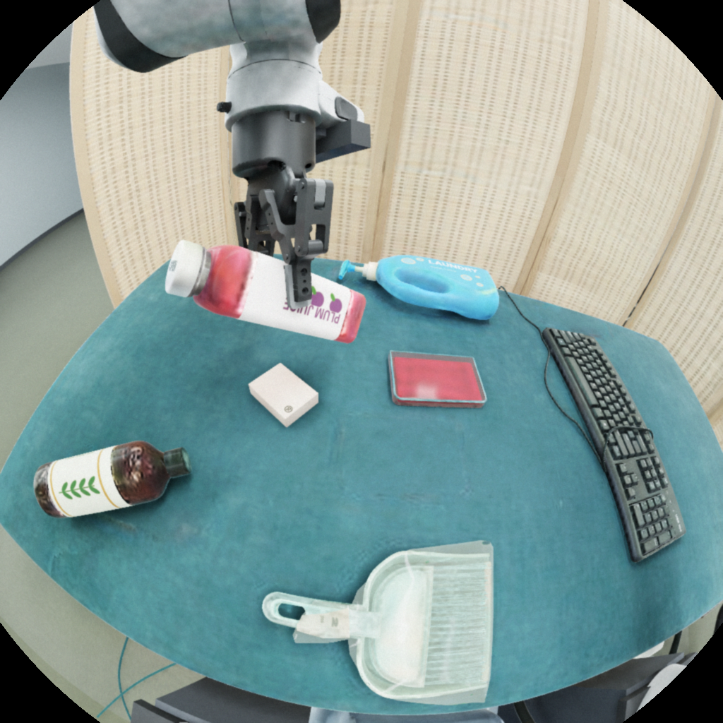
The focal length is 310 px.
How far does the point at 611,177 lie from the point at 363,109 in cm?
72.2

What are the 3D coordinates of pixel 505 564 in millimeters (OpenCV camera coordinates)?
(149, 209, 244)

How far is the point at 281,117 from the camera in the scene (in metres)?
0.181

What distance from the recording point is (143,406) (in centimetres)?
33.4

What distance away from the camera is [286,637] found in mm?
185

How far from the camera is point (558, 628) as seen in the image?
18.5 centimetres

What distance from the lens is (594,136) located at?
49.2cm

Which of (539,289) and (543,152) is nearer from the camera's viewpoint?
(543,152)

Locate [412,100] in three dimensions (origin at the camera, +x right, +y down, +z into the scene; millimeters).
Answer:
(129, -658, 571)

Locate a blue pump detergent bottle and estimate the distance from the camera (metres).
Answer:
(413, 282), 0.539 metres

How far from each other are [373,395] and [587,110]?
0.896 meters

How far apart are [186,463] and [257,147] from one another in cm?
28.9

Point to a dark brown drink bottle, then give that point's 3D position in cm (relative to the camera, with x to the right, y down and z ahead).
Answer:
[123, 479], at (-22.2, 11.0, 21.1)

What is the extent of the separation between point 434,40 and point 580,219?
2.079 feet

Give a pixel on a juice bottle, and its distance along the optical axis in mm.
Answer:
(332, 313), 290 mm

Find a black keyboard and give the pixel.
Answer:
(640, 506)

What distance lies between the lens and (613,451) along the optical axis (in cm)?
32.4

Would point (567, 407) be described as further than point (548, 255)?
No

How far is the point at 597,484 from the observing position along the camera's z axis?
0.308 metres

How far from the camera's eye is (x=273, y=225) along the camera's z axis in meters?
0.221

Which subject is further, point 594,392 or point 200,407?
point 594,392

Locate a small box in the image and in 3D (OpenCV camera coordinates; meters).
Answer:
[284,406], at (-0.088, 0.051, 0.342)

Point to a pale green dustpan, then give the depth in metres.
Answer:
(431, 603), 0.196 metres
